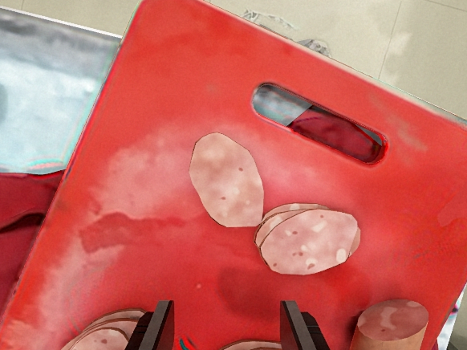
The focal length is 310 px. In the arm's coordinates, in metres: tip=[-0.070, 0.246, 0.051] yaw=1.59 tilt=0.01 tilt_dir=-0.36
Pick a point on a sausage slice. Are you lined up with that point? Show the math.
Sausage slice: pixel (234, 204)
Going straight down, the gripper lands at: (227, 273)
Offset right in the image ≈ 0.005 m
Offset up in the image ≈ 0.045 m
Image right, in the arm's axes = (cos(yaw), sin(yaw)) = (cos(1.59), sin(1.59)) = (-0.019, 1.000)
Image up, in the arm's axes = (-sin(yaw), cos(yaw)) = (-1.000, -0.019)
Move = offset right × image right + offset up × image up = 0.005 × (-0.019, 1.000) + 0.045 × (-1.000, -0.019) = (-0.045, 0.004) m
Goal = tip + move = (-0.070, 0.246) + (-0.045, 0.004) = (-0.115, 0.250) m
Length of the move = √((-0.045)² + 0.004²) = 0.045 m
Lined up (within 0.02 m)? 0.045 ≥ 0.02, so no
